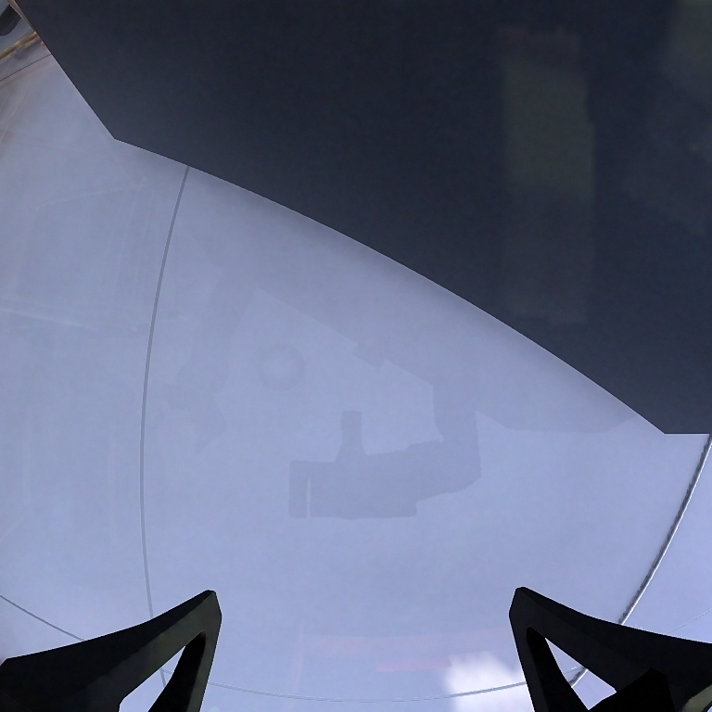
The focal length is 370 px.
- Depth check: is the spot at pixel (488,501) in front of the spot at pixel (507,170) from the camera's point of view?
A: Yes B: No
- B
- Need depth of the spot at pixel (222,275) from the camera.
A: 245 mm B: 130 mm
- A
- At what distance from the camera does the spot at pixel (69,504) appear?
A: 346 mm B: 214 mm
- B
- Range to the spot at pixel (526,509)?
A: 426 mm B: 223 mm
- B
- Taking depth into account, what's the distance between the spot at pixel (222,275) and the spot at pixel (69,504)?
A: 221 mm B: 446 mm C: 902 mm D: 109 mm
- A
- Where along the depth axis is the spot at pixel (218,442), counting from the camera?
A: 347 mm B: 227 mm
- B
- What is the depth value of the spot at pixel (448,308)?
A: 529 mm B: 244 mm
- B
